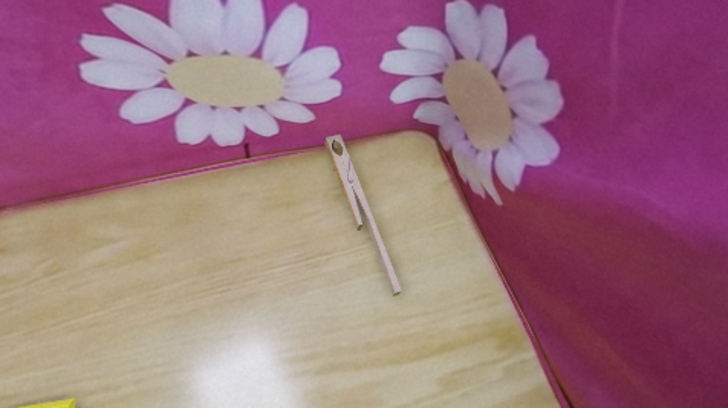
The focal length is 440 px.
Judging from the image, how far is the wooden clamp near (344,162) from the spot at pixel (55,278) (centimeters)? approximately 26.7 centimetres
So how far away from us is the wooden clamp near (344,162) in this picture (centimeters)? approximately 42.4 centimetres
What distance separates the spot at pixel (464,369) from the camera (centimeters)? approximately 37.0 centimetres
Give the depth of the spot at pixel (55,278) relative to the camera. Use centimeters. approximately 35.0 centimetres
